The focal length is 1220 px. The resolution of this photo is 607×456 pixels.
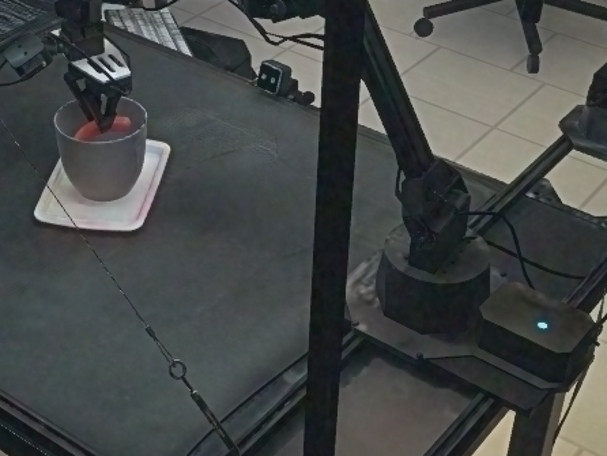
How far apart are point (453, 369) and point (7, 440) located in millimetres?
498

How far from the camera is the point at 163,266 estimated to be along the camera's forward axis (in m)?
1.541

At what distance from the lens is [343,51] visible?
80.6 cm

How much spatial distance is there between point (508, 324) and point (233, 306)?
0.334m

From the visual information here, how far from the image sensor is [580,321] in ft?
4.520

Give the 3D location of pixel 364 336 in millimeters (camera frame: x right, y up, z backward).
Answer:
(70, -126, -1417)

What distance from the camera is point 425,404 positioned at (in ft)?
4.488

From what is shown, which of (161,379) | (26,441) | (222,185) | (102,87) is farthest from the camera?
(222,185)

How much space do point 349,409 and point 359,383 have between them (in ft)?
0.144

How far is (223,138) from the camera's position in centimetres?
179.0

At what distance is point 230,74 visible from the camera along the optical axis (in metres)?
1.947

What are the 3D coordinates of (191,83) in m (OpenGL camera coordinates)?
(-0.178, 0.228, -1.915)

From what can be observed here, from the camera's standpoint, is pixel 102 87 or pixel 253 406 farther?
pixel 102 87

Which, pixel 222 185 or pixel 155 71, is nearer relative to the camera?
pixel 222 185

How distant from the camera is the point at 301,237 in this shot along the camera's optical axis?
1.604 metres

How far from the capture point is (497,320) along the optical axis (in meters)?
1.373

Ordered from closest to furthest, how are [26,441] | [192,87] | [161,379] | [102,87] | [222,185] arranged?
1. [26,441]
2. [161,379]
3. [102,87]
4. [222,185]
5. [192,87]

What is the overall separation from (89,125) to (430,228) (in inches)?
20.11

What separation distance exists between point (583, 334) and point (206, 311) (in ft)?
1.450

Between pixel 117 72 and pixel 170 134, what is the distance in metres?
0.293

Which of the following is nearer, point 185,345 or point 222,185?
point 185,345

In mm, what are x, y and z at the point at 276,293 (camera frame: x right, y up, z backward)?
(-33, -81, -1509)

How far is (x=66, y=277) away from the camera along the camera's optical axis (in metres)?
1.513
